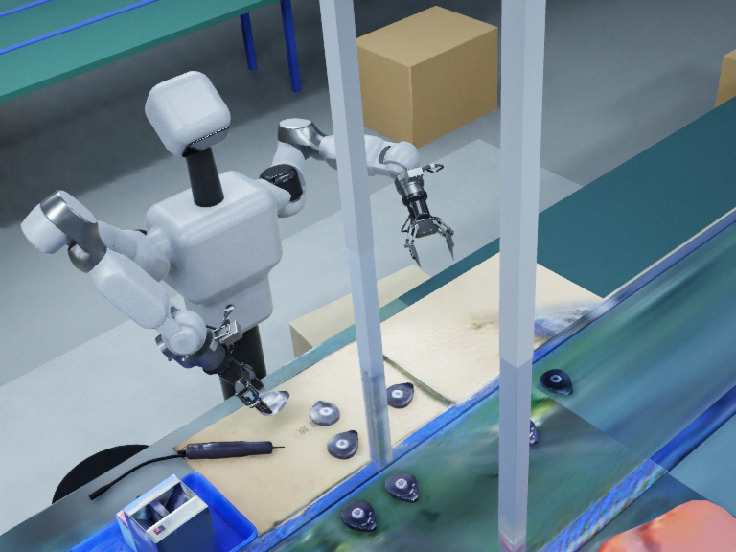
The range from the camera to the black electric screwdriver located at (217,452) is 2.23 meters.
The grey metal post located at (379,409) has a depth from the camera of 2.08 meters.
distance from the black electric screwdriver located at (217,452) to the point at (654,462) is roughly 0.97 meters
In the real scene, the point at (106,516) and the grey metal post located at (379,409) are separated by 0.65 meters, point to point.
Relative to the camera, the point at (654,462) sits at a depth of 2.14 meters.
